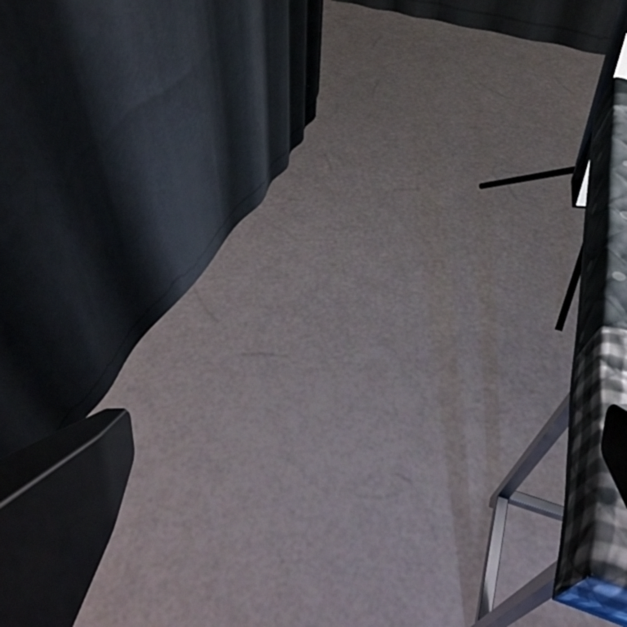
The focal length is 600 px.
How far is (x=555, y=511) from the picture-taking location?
1.037 meters

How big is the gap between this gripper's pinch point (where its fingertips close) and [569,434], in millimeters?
350

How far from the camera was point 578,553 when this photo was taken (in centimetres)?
33.5

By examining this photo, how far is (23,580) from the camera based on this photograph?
0.075 metres

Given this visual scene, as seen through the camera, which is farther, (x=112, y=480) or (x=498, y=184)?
(x=498, y=184)

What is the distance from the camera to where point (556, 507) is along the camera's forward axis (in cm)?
104.1

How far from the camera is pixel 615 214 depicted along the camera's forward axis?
1.555ft

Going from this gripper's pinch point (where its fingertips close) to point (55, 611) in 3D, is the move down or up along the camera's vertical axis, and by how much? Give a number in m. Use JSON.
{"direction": "down", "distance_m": 0.019}

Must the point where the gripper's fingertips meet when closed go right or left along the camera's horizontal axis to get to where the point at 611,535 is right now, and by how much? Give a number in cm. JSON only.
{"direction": "right", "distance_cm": 15.1}

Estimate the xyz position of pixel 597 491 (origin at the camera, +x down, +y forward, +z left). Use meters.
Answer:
(0.101, 0.342, -0.161)

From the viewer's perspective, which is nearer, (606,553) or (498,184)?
(606,553)

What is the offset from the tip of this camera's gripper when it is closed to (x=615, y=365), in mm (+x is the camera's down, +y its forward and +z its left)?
(12, 280, -186)

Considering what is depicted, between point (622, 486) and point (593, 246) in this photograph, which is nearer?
point (622, 486)

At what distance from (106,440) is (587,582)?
1.015 feet

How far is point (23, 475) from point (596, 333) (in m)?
0.412

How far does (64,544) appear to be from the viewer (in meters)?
0.085

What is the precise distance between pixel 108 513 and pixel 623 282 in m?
0.424

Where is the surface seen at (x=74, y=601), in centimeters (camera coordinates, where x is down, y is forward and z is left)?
(4.2, 8.8, 3.5)

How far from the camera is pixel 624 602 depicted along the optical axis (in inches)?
12.55

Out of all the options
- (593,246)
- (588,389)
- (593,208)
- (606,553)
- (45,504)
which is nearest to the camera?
(45,504)

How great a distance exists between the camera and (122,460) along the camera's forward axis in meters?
0.105

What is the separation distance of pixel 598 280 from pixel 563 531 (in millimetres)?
186

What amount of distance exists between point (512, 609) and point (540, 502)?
1.026ft

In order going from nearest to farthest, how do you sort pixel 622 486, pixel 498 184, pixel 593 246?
pixel 622 486 < pixel 593 246 < pixel 498 184

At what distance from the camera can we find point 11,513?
72 millimetres

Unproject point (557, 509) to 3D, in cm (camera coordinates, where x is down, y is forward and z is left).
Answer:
(33.8, 103.9, -42.1)
